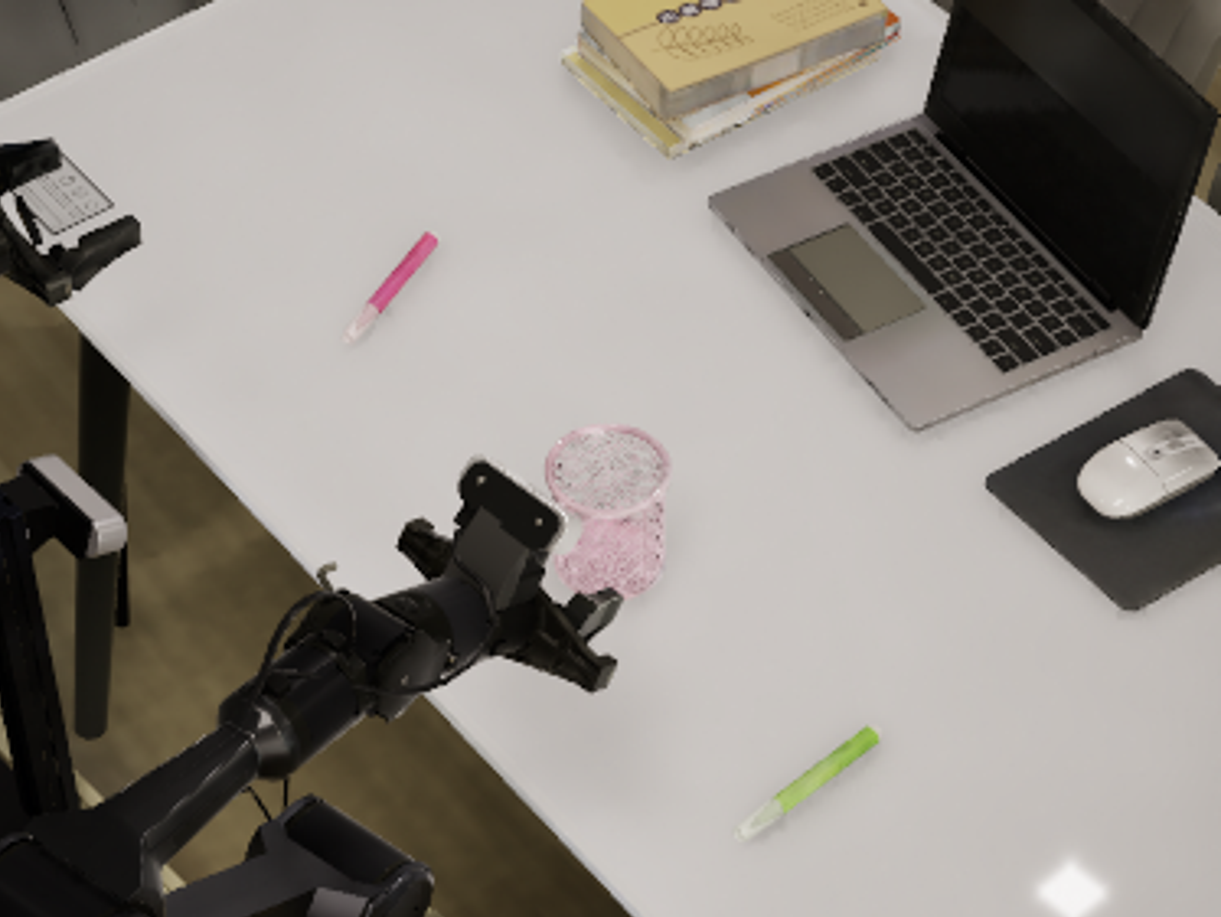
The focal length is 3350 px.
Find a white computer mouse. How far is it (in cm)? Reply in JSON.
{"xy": [1111, 471], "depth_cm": 237.1}
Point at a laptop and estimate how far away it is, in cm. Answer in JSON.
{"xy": [987, 197], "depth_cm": 260.4}
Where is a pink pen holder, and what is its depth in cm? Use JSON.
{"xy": [634, 559], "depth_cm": 237.2}
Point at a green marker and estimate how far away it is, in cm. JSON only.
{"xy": [817, 778], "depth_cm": 221.8}
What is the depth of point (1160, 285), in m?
2.464
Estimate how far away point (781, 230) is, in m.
2.589
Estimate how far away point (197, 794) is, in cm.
182.9
